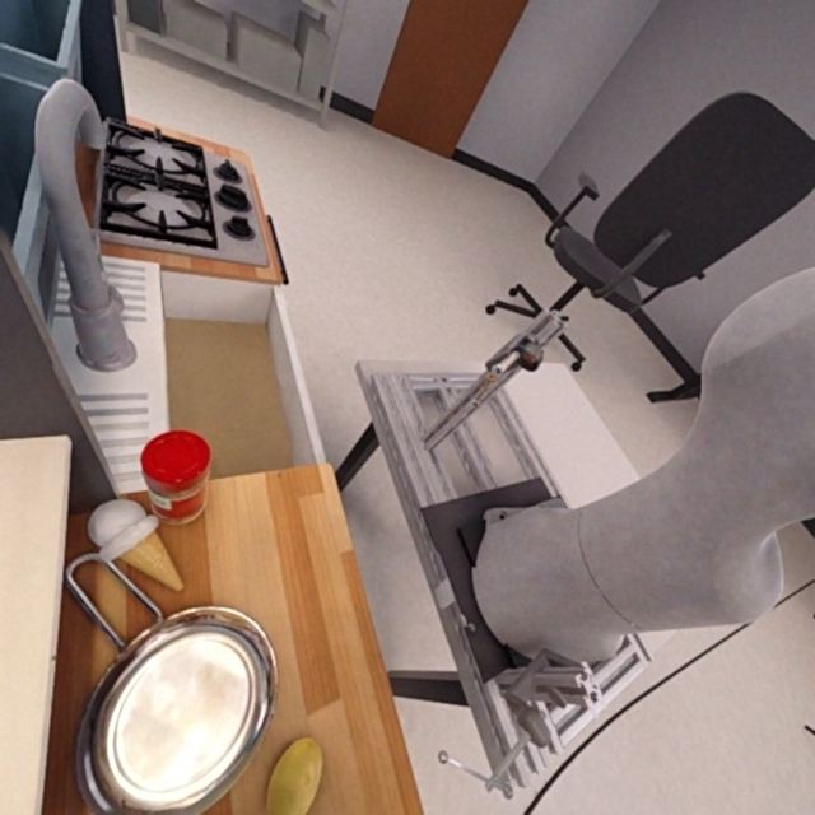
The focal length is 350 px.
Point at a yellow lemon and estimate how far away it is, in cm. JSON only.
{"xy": [297, 762], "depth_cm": 25.0}
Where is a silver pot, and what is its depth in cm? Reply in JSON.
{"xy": [136, 737], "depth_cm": 21.1}
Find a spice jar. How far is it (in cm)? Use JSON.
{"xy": [166, 507], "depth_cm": 28.7}
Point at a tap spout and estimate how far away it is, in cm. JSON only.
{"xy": [63, 108], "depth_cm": 23.5}
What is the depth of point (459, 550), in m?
0.41
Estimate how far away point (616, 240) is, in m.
1.38
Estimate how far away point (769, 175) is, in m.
1.10
